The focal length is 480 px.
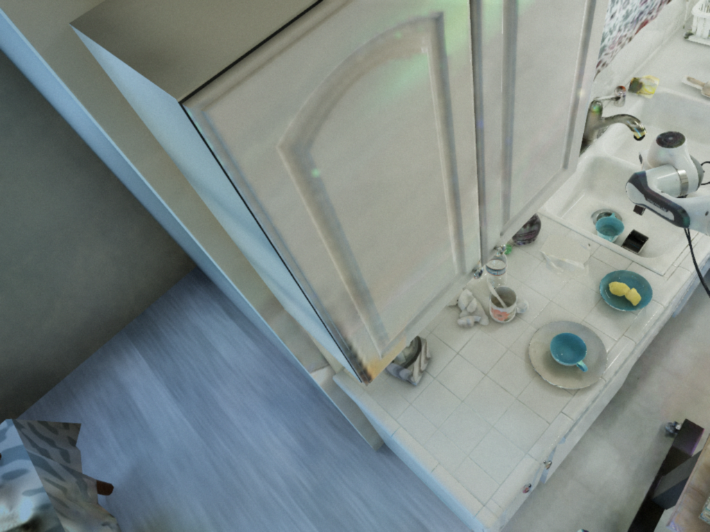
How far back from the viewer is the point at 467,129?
77.7 centimetres

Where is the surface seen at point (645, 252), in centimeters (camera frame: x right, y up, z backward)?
(108.4, 5.1, -180.1)

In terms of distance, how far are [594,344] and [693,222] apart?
0.445 meters

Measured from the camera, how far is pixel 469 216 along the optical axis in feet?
3.111

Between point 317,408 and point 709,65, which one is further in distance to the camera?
point 317,408

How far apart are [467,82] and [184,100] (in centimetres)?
43.1

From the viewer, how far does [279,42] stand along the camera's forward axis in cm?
47.1

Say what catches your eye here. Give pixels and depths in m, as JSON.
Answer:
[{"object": "white flowered mug", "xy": [506, 292], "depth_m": 1.552}, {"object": "cabinet door", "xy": [338, 181], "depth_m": 0.629}, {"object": "flat beige packaging", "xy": [555, 250], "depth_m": 1.668}, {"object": "crumpled white sheet", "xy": [473, 307], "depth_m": 1.595}, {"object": "striped tissue box", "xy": [421, 354], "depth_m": 1.459}]

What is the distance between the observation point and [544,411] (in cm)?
139.3

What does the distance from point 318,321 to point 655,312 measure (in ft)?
3.822

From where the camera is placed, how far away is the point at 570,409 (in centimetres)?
137.7

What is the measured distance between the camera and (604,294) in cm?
152.4

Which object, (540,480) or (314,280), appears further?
(540,480)

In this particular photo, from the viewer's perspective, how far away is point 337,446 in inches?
94.04

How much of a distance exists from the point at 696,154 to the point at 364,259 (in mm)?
1900

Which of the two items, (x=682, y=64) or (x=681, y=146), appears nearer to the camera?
(x=681, y=146)

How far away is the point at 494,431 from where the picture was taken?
1394mm

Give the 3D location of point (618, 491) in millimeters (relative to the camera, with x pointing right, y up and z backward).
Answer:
(1100, -944, -2015)
